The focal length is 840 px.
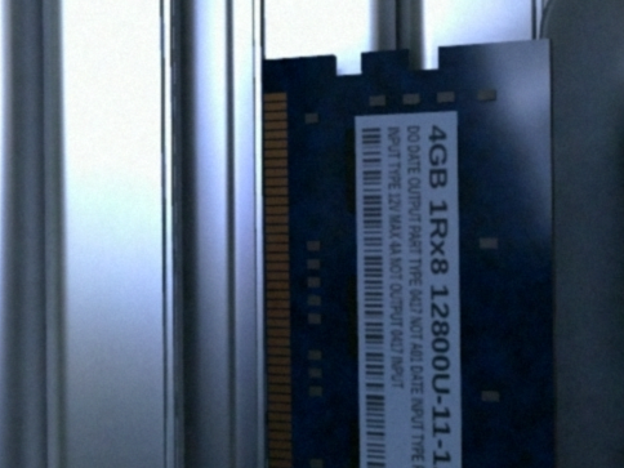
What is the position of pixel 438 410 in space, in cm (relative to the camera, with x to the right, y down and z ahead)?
(1.3, 1.8, 8.3)

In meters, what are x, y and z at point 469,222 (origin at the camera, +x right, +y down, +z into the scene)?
(0.016, -0.001, 0.083)

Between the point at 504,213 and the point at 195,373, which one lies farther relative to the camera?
the point at 195,373

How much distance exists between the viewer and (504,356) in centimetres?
8.2

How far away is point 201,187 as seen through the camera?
104 millimetres

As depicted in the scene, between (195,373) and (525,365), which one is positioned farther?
(195,373)

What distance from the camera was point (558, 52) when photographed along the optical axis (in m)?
0.081

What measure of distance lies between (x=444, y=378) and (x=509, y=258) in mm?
14

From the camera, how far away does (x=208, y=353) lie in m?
0.105

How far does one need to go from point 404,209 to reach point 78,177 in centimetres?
3.6

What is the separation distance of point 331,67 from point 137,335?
3.6cm

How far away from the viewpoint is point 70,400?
0.093m

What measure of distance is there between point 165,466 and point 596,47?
6.3 centimetres

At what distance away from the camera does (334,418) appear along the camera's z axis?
88 mm

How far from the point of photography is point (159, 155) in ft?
0.301

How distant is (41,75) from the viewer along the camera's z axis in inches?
3.80
